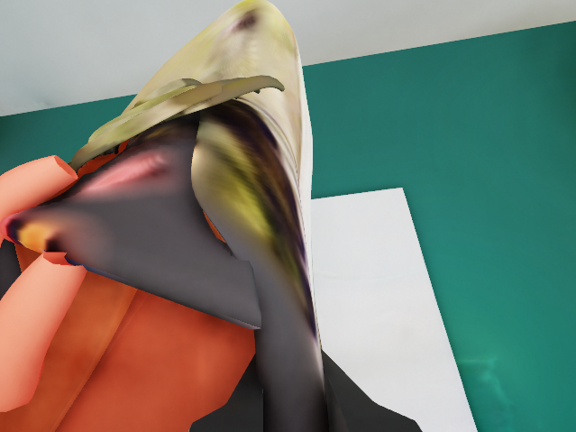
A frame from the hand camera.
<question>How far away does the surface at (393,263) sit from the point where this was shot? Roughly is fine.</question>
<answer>26 centimetres.</answer>
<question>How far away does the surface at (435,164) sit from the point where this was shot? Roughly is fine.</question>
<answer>31 centimetres.</answer>
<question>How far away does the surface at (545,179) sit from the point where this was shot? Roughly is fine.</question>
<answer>29 centimetres.</answer>
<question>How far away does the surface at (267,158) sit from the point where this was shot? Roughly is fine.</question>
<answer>8 centimetres.</answer>
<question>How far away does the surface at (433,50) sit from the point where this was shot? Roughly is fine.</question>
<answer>38 centimetres.</answer>
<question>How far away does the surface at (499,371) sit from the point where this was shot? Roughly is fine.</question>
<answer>23 centimetres.</answer>
